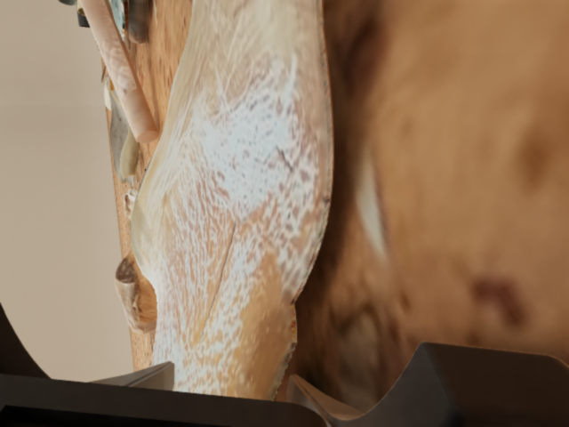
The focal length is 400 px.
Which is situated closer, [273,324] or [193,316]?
[273,324]

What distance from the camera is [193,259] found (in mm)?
256

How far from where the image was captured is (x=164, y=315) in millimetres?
299

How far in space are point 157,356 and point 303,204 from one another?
21.6 centimetres

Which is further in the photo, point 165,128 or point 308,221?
point 165,128

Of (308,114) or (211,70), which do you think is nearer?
(308,114)

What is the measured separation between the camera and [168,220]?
29.9cm

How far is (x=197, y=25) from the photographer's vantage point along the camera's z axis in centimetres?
19.2

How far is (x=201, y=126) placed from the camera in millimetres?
228

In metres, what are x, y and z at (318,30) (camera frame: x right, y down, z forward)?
(0.007, -0.039, 0.085)

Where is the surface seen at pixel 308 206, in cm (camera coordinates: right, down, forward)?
(0.7, -0.2, 11.8)

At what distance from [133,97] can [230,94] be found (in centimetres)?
32.9

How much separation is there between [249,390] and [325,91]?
0.342 ft

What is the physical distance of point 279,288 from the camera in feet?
0.444

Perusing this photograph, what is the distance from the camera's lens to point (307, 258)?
0.117 meters

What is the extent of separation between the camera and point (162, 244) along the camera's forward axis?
316mm
